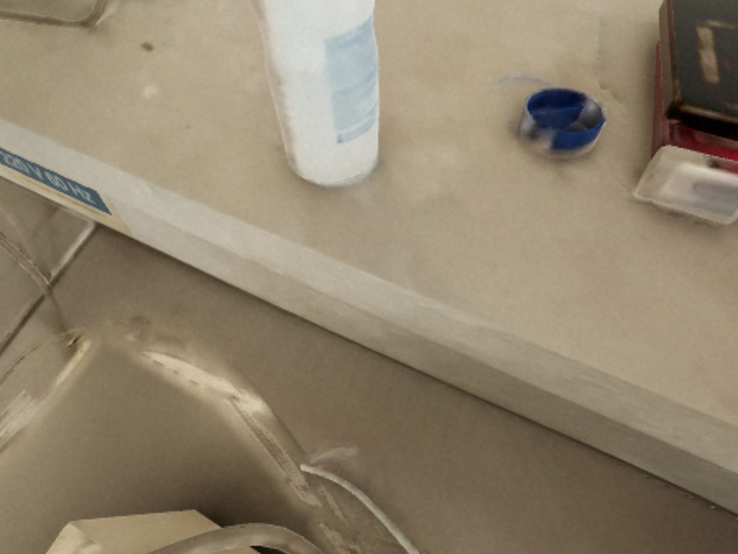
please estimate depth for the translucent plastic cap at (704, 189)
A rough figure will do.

18 cm

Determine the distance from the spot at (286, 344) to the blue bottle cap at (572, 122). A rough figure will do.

21 cm

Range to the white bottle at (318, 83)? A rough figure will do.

17 cm

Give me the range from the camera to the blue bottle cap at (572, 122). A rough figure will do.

23 cm

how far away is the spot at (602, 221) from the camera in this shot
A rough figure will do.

20 cm

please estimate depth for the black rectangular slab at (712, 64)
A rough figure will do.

21 cm

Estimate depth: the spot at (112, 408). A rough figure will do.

27 cm

